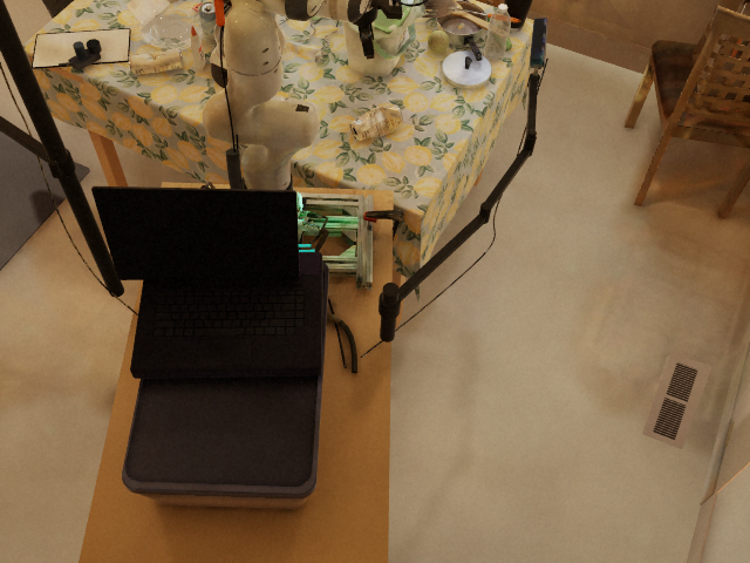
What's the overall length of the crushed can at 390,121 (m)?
0.15 m.
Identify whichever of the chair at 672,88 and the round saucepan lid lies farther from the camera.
The chair.
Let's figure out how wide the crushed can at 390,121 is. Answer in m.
0.08 m.
